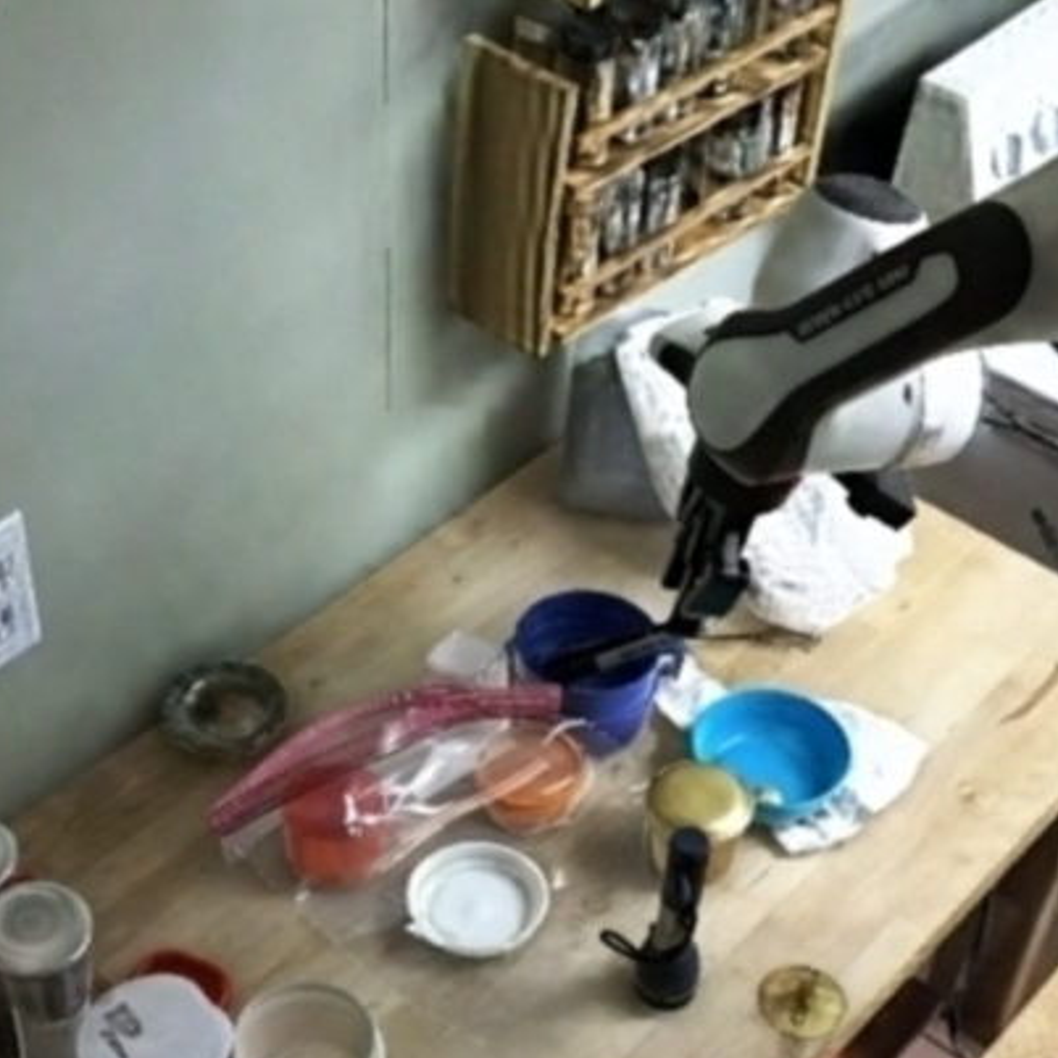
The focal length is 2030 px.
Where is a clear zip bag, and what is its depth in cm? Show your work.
Position in the image: (440, 790)
Edges: (338, 710), (568, 965)
Size in pixels = √((568 - 338)² + (965 - 710)²) = 343 px
Actual size ≈ 24.0 cm
Distance = focal length · actual size / size in pixels = 2030 · 24.0 / 343 = 142.0 cm
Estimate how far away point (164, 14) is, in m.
1.168
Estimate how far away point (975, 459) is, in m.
1.950
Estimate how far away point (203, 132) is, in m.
1.243
